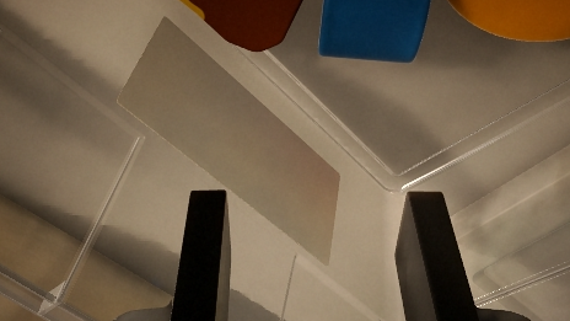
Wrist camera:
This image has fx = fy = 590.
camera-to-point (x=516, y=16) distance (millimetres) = 177
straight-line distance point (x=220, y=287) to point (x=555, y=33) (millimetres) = 136
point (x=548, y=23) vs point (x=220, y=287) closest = point (x=220, y=287)
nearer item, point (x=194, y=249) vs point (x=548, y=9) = point (x=194, y=249)
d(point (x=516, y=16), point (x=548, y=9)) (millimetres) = 9
